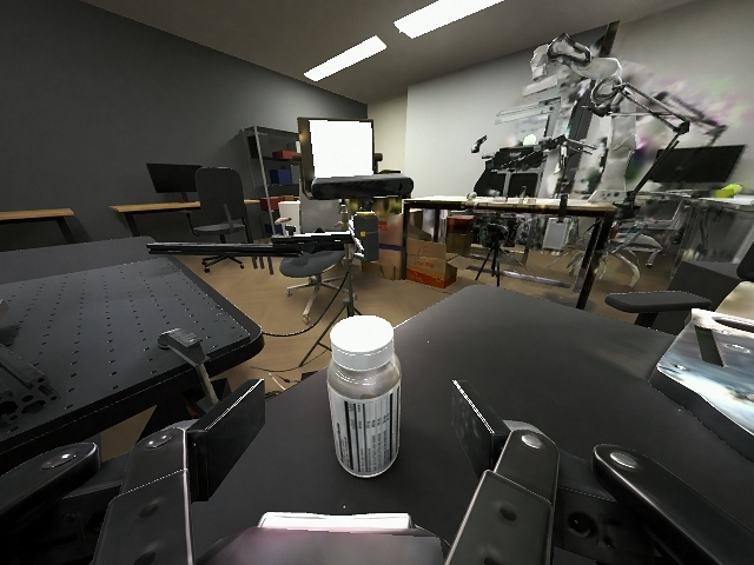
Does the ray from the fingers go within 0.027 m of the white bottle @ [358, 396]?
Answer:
Yes
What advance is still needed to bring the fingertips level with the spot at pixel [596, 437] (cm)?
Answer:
Approximately 6.8 cm
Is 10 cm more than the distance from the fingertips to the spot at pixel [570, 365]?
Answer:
No
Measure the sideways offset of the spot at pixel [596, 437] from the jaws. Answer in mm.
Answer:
Right: 187 mm
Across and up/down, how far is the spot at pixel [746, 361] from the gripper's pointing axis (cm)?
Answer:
Right: 38.3 cm, down: 3.2 cm
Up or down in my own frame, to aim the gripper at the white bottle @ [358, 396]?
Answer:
Down
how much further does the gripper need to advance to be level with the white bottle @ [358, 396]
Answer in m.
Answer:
Approximately 0.016 m
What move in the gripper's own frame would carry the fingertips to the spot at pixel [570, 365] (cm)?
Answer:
Right: 22.7 cm, down: 4.6 cm, forward: 14.5 cm
